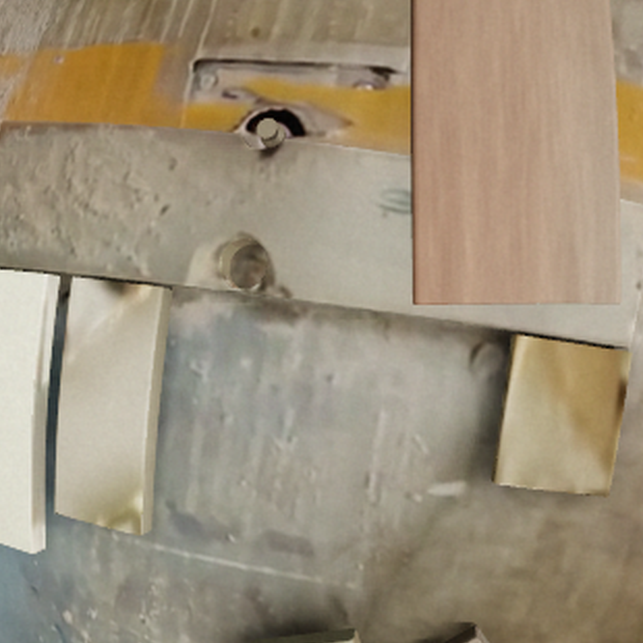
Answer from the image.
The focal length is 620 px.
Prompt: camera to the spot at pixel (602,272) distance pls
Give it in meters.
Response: 0.127 m

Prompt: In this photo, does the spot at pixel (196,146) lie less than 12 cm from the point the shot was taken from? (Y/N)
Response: N

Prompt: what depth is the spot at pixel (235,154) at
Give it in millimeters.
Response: 249 mm

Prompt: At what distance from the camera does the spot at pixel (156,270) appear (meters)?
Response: 0.254 m

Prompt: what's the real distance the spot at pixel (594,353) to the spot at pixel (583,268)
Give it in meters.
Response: 0.105 m

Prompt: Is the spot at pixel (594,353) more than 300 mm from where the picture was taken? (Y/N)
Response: N

